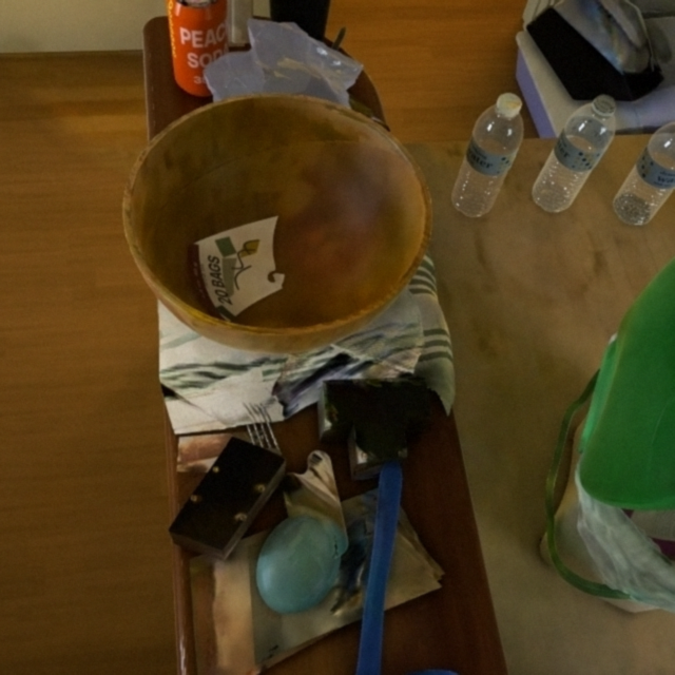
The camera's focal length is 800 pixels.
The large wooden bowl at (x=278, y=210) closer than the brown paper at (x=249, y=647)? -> nope
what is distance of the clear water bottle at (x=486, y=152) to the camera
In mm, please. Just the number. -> 992
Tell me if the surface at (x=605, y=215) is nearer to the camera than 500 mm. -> nope
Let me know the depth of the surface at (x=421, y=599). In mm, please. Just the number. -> 710
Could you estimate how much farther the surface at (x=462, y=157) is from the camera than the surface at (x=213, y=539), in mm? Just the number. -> 489
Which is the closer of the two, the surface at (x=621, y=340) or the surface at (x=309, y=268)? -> surface at (x=621, y=340)
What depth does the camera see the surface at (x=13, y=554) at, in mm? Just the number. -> 1704
